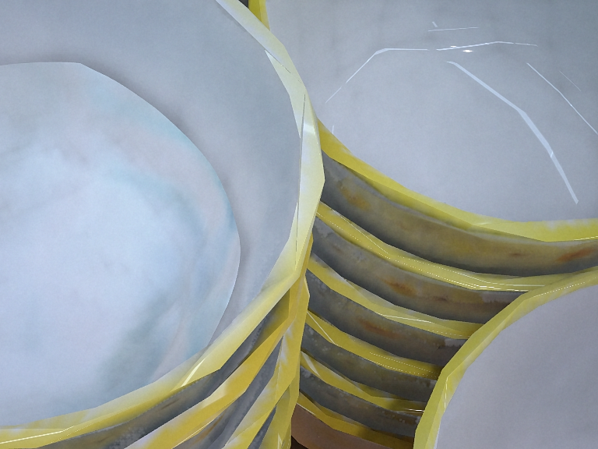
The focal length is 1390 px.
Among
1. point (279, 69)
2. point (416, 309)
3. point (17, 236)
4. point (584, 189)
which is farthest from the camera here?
point (584, 189)

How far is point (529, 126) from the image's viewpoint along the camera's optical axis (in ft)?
1.22

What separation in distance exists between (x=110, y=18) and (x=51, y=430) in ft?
0.35

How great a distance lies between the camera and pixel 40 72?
303 mm

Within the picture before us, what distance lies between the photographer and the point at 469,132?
37.1cm

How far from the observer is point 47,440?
0.717 feet

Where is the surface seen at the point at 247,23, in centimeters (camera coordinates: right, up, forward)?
(-1.0, 3.9, 27.4)

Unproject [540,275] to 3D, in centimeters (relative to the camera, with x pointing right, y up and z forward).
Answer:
(5.3, -1.1, 30.4)

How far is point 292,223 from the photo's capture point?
9.75 inches

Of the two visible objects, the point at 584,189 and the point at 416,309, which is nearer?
the point at 416,309

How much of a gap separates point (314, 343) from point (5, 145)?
0.10 meters

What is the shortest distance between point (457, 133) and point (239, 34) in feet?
0.36

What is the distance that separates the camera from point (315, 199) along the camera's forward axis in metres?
0.25

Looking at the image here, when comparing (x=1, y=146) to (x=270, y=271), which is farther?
(x=1, y=146)

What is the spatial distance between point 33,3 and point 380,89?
111 millimetres

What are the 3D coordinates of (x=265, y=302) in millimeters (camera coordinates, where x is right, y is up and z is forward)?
(-6, -13, 237)

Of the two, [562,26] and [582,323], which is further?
[562,26]

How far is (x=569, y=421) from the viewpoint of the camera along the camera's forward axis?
1.071 feet

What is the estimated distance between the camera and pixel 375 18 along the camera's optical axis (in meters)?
0.37

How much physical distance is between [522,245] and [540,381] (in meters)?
0.04

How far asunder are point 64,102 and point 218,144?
3.9 cm

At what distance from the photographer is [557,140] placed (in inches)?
14.59

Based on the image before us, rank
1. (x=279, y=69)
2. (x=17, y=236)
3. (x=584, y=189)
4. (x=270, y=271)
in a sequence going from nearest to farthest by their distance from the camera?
(x=270, y=271), (x=279, y=69), (x=17, y=236), (x=584, y=189)
